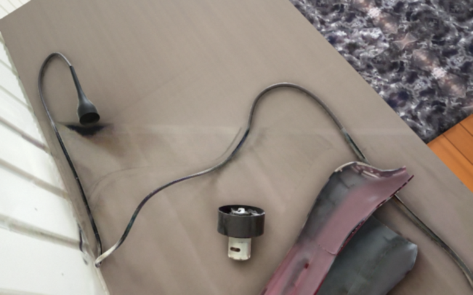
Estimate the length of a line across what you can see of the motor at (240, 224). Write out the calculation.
Physical size: about 6.5 cm
Endpoints: (239, 259), (241, 205)
Size in pixels = sqrt((241 - 239)^2 + (259 - 205)^2) = 54 px
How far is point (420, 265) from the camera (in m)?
0.454
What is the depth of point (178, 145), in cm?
57.2
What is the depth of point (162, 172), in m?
0.562
